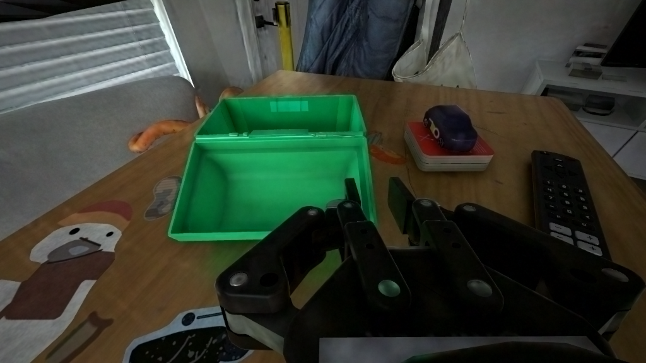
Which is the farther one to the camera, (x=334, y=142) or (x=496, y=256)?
(x=334, y=142)

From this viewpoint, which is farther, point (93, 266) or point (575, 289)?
point (93, 266)

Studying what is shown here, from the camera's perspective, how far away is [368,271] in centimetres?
7.3

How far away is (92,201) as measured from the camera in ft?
0.73

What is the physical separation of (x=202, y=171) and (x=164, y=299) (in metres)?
0.09

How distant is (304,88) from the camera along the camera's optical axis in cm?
43.4

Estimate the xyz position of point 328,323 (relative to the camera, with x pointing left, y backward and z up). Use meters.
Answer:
(-0.002, -0.065, -0.039)

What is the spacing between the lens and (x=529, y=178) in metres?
0.24

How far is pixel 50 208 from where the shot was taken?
767 millimetres

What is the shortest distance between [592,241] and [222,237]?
10.07 inches

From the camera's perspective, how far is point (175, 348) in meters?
0.14

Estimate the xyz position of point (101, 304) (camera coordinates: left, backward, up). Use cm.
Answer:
(14.3, -15.4, -7.9)

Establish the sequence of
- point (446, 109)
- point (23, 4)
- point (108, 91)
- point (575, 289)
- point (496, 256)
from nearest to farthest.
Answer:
point (23, 4)
point (575, 289)
point (496, 256)
point (446, 109)
point (108, 91)

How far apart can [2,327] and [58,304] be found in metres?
0.03

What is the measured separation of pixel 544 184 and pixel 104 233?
0.38 m

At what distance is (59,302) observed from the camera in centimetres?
15.5

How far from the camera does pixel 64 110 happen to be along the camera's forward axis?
77.7 cm

